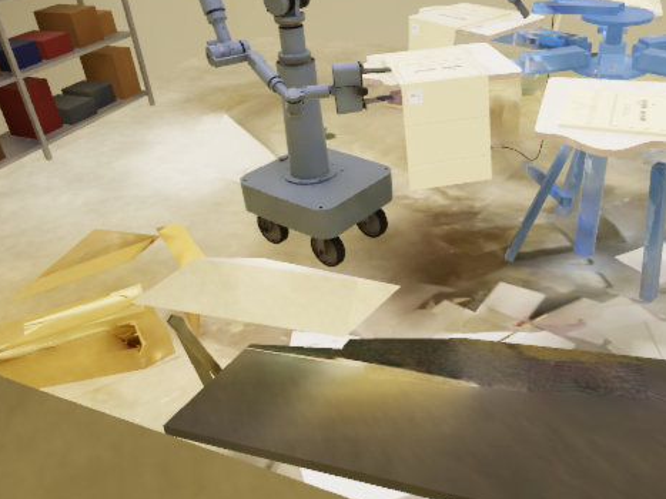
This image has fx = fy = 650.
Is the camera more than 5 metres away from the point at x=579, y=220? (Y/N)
N
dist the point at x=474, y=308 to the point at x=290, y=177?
1.01 metres
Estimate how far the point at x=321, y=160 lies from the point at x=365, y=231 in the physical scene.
0.43 metres
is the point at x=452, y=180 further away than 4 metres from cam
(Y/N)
N
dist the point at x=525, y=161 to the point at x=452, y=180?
0.87 metres
